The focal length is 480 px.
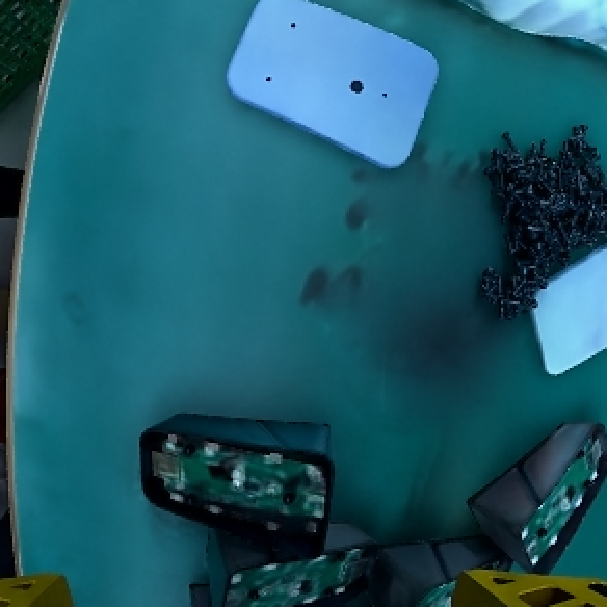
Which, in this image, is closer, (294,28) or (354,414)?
(294,28)

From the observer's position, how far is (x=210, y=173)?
0.513 feet

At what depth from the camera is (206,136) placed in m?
0.154

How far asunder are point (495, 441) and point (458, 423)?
0.078ft

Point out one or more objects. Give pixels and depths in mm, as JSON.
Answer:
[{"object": "white plastic cover", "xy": [296, 65], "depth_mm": 149}, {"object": "small white cover", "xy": [566, 312], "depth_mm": 181}]

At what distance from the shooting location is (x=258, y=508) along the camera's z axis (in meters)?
0.152

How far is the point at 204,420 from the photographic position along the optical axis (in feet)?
0.543

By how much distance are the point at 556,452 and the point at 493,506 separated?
3.6 cm

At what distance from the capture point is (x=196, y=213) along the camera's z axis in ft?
0.519

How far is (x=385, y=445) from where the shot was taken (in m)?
0.185

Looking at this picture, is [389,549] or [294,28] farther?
[389,549]

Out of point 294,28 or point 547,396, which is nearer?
point 294,28

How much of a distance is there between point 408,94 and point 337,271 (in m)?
0.069

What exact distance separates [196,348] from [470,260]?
0.108m

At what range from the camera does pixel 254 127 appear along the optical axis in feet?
0.509

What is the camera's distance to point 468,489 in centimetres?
19.6

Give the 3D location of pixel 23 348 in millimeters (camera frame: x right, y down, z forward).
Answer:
(-106, 18, 159)

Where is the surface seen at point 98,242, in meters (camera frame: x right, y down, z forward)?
(-0.072, -0.021, 0.155)
